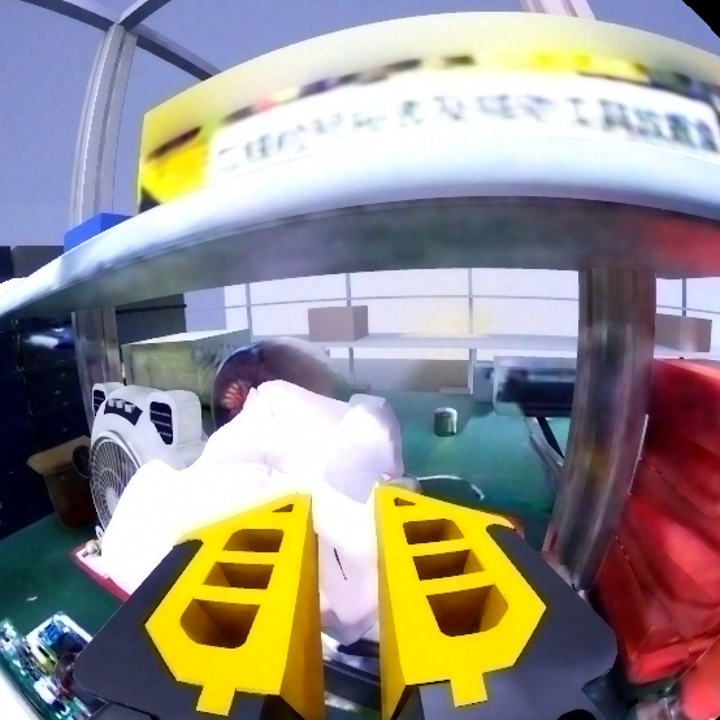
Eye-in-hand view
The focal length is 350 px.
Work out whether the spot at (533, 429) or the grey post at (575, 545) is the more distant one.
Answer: the spot at (533, 429)
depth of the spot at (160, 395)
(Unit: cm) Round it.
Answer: about 28 centimetres
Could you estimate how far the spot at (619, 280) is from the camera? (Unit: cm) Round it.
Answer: about 24 centimetres
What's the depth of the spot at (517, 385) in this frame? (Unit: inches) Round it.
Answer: about 34 inches
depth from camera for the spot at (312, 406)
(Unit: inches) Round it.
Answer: about 5 inches
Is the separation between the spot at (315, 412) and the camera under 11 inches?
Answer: yes
